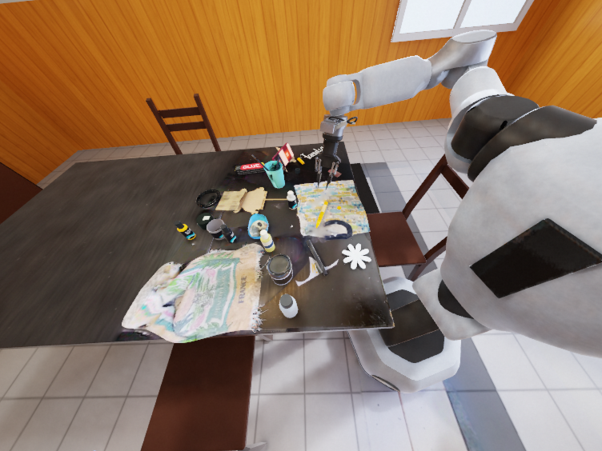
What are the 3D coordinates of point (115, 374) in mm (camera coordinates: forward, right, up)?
(1146, -1144, -922)

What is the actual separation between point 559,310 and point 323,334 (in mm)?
1152

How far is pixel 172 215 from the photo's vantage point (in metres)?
0.81

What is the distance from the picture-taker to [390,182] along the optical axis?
2010 millimetres

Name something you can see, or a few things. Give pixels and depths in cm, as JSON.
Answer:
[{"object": "wooden sign", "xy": [252, 205], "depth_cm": 80.6}, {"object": "printed tea towel", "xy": [168, 306], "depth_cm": 56.0}, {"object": "patterned cloth", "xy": [312, 194], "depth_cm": 82.1}, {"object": "blue bowl", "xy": [258, 225], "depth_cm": 73.7}]

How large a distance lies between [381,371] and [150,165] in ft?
5.32

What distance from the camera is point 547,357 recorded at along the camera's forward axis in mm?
1052

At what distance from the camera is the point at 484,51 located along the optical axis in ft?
1.52

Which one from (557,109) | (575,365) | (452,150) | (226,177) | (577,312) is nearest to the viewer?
(577,312)

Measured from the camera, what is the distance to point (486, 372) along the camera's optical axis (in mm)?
1031

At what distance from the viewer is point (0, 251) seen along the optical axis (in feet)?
2.46

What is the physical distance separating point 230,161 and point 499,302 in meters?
1.13

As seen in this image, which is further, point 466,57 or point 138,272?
point 138,272

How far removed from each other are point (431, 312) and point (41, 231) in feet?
5.03

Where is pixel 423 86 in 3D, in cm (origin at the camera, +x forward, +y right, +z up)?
(52.1, 34.6, 39.4)

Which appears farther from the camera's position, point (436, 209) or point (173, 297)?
point (436, 209)

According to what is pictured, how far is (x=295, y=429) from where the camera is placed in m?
0.95

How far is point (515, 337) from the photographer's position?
3.658ft
